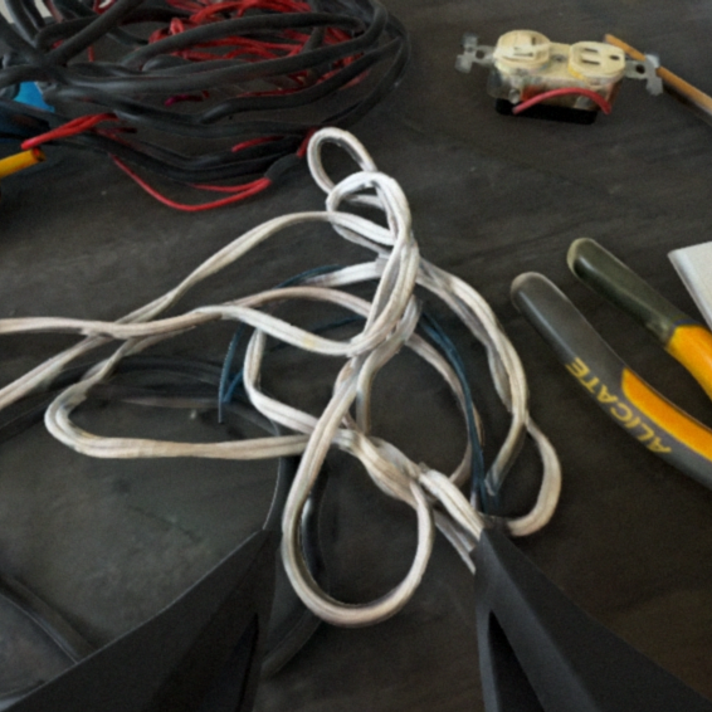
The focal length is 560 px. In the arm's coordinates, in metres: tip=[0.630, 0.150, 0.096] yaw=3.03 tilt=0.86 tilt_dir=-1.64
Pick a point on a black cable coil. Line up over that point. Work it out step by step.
Black cable coil: at (35, 59)
Going straight down, the gripper lands at: (387, 594)
Error right in the image ≈ -0.175 m
Error up in the image ≈ 0.224 m
Image right, in the arm's axes = (cos(yaw), sin(yaw)) = (cos(3.03), sin(3.03)) = (-0.994, 0.111)
Image up, in the arm's axes = (-sin(yaw), cos(yaw)) = (-0.111, -0.994)
Move = error right × image right + error up × image up = -0.175 × (-0.994, 0.111) + 0.224 × (-0.111, -0.994) = (0.149, -0.242) m
New position = tip + move = (0.630, 0.150) + (0.149, -0.242) = (0.779, -0.092) m
Length of the move = √(0.149² + (-0.242)²) = 0.284 m
Lined up before the move (within 0.02 m)? 0.284 ≥ 0.02, so no
